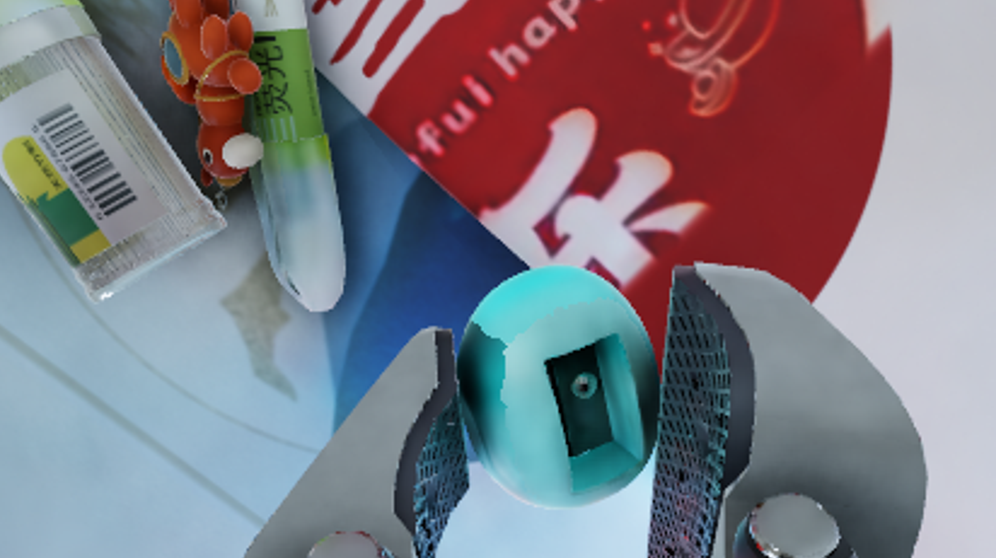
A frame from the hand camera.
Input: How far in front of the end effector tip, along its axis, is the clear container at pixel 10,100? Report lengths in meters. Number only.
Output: 0.092
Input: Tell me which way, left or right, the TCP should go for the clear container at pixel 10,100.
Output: left
